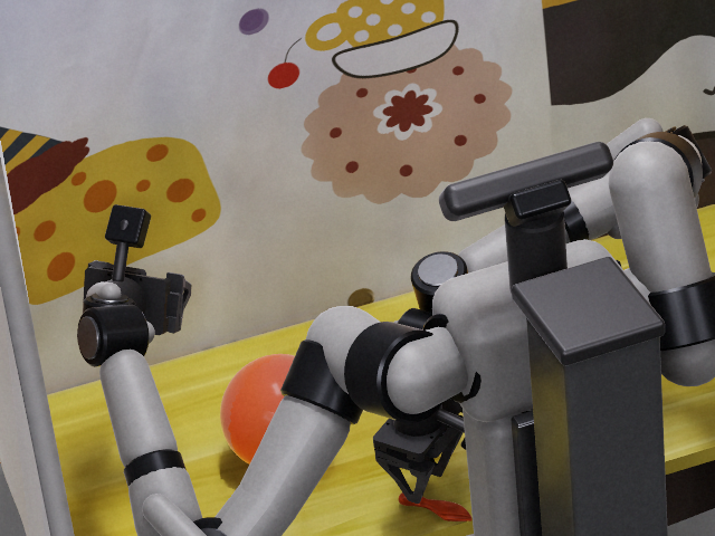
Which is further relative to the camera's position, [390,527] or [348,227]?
[348,227]

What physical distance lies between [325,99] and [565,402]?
0.769m

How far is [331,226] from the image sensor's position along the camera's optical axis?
3582mm

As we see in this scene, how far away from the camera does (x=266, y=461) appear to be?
3.006 metres

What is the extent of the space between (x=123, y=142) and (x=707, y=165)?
2.247ft

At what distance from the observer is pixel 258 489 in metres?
3.001

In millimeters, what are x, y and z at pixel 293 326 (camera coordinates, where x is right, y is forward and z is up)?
(-81, 3654, -74)

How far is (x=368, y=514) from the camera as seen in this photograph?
3.344 m

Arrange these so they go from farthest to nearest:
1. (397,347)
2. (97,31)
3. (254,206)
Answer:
1. (254,206)
2. (97,31)
3. (397,347)

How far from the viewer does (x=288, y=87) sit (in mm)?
3439

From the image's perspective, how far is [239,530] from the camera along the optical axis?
2997 mm

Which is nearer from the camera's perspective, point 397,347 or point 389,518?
point 397,347

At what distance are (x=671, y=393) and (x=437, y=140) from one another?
423 millimetres

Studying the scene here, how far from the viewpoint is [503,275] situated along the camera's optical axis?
2.984m

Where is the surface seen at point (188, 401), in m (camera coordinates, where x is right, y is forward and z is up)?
(-0.207, 3.548, -0.163)

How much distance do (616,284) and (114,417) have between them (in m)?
0.581

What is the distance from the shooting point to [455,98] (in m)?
3.534

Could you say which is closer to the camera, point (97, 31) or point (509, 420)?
point (509, 420)

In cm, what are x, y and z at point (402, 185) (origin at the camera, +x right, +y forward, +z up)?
(5.6, 358.5, 10.1)

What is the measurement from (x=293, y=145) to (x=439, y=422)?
0.428 metres

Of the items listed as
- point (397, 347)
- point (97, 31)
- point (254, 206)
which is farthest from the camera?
point (254, 206)

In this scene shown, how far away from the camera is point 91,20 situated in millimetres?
3284

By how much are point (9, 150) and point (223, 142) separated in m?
0.258
